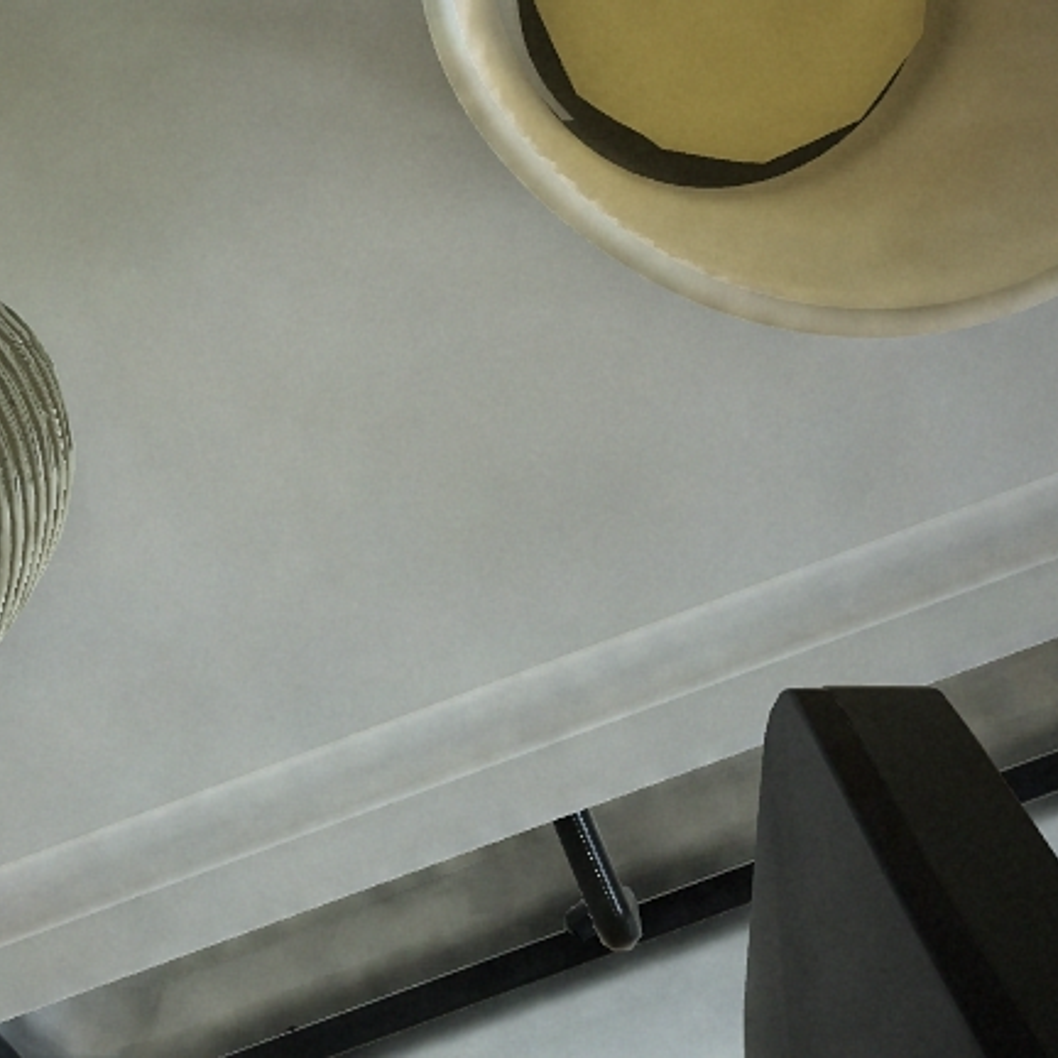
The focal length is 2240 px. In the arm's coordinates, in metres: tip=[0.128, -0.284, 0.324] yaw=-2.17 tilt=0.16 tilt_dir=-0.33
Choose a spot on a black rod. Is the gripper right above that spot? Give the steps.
Black rod: at (611, 904)
Where the gripper would land: (318, 380)
Gap right in the picture ~ 0.046 m
Gap up in the picture ~ -0.086 m
Picture right, in the arm's axes = (cos(yaw), sin(yaw)) = (cos(-2.17), sin(-2.17)) = (-0.564, -0.826)
Picture up, in the arm's axes = (-sin(yaw), cos(yaw)) = (0.826, -0.564)
Move = gap right * picture right + gap up * picture up = 0.046 * (-0.564, -0.826) + (-0.086) * (0.826, -0.564) = (-0.097, 0.011) m
Goal = tip + move = (0.128, -0.284) + (-0.097, 0.011) = (0.031, -0.273) m
Distance to move = sqrt((-0.097)**2 + 0.011**2) = 0.098 m
Lined up (within 0.02 m)? 0.098 >= 0.02, so no
